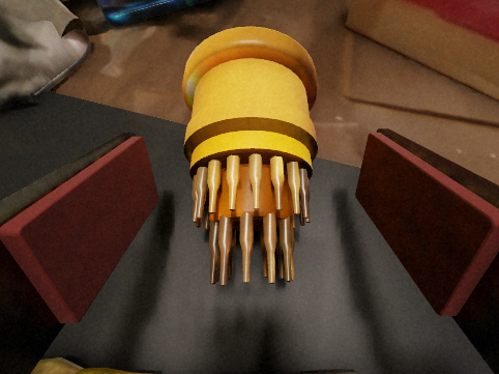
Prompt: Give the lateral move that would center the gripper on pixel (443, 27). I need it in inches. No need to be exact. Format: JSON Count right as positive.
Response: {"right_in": 4}

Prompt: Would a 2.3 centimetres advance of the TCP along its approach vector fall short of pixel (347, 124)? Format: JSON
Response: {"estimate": true}

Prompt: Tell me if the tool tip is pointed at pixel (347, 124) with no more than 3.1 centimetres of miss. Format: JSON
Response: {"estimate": false}

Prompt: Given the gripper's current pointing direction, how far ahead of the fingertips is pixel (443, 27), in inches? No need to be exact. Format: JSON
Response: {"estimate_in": 3}

